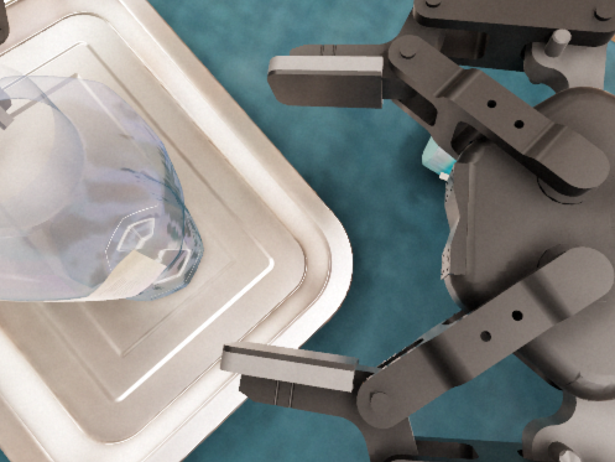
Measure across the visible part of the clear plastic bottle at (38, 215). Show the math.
True span ~ 5.1 cm
Edges: (38, 75), (38, 301)
Apparent span = 301 - 75 = 226 px
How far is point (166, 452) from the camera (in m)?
0.21
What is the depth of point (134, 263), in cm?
10.8
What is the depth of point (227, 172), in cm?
26.1
